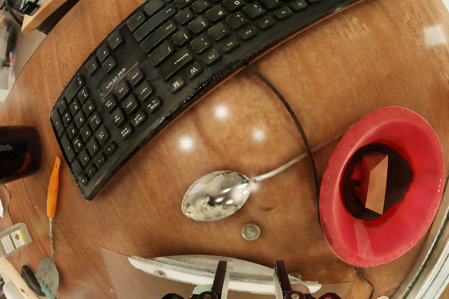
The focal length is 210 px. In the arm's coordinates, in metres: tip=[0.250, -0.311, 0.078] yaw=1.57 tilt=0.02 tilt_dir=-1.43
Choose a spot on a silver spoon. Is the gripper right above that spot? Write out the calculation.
Silver spoon: at (220, 189)
Going straight down, the gripper lands at: (251, 238)
Error right in the picture: about -0.029 m
Error up in the picture: about 0.050 m
Picture right, in the arm's axes = (cos(yaw), sin(yaw)) = (cos(1.57), sin(1.57)) = (0.001, 1.000)
Picture up, in the arm's axes = (-sin(yaw), cos(yaw)) = (-1.000, 0.001)
Move = error right * picture right + error up * picture up = -0.029 * (0.001, 1.000) + 0.050 * (-1.000, 0.001) = (-0.050, -0.029) m
Target = tip + move = (0.250, -0.311) + (-0.050, -0.029) = (0.200, -0.340) m
Length of the move = sqrt((-0.050)^2 + (-0.029)^2) = 0.058 m
Lined up (within 0.02 m)? 0.058 >= 0.02, so no
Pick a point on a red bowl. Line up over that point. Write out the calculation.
Red bowl: at (411, 137)
Going straight down, the gripper lands at: (251, 238)
Error right in the picture: about 0.149 m
Error up in the picture: about 0.104 m
Picture right, in the arm's axes = (cos(yaw), sin(yaw)) = (cos(1.57), sin(1.57)) = (0.001, 1.000)
Picture up, in the arm's axes = (-sin(yaw), cos(yaw)) = (-1.000, 0.001)
Move = error right * picture right + error up * picture up = 0.149 * (0.001, 1.000) + 0.104 * (-1.000, 0.001) = (-0.104, 0.149) m
Target = tip + move = (0.250, -0.311) + (-0.104, 0.149) = (0.146, -0.162) m
Length of the move = sqrt((-0.104)^2 + 0.149^2) = 0.182 m
Lined up to begin with (within 0.02 m)? 0.182 >= 0.02, so no
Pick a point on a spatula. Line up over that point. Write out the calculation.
Spatula: at (50, 270)
Going straight down, the gripper lands at: (251, 238)
Error right in the picture: about -0.377 m
Error up in the picture: about -0.129 m
Picture right, in the arm's axes = (cos(yaw), sin(yaw)) = (cos(1.57), sin(1.57)) = (0.001, 1.000)
Picture up, in the arm's axes = (-sin(yaw), cos(yaw)) = (-1.000, 0.001)
Move = error right * picture right + error up * picture up = -0.377 * (0.001, 1.000) + (-0.129) * (-1.000, 0.001) = (0.129, -0.377) m
Target = tip + move = (0.250, -0.311) + (0.129, -0.377) = (0.379, -0.688) m
Length of the move = sqrt(0.129^2 + (-0.377)^2) = 0.398 m
Lined up to begin with (within 0.02 m)? 0.398 >= 0.02, so no
